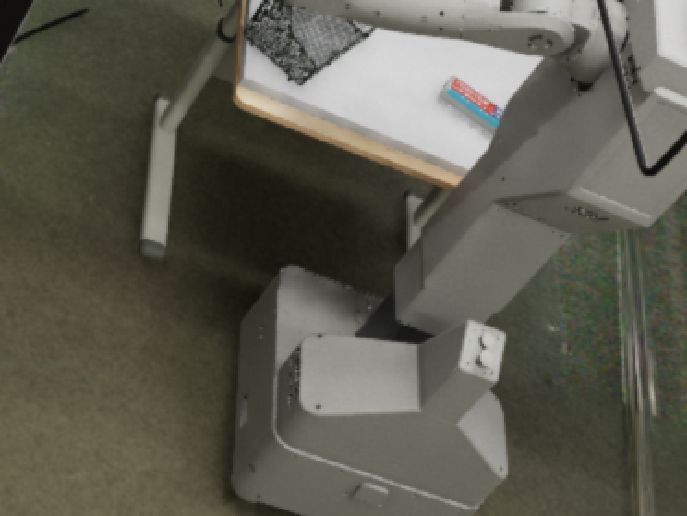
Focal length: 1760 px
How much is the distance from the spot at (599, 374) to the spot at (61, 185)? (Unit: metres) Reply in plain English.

1.48 meters

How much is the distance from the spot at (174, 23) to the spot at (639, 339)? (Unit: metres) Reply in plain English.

1.47 meters

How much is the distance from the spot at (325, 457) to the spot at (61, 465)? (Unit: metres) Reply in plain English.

0.53 meters

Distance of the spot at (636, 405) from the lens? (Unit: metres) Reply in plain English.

It's 4.45 meters away.

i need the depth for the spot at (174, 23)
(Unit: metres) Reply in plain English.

About 4.58 meters.

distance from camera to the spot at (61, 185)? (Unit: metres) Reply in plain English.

The spot at (61, 185) sits about 4.02 meters away.

